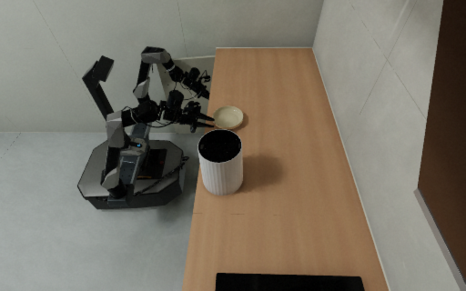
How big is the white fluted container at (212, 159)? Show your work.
Real size: about 23.9 cm
Edge pixels: (218, 129), (222, 195)
Apparent size = sqrt((222 - 218)^2 + (195 - 129)^2) = 66 px
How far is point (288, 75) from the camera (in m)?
1.384
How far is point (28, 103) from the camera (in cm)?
198.3
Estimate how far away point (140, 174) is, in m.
1.741
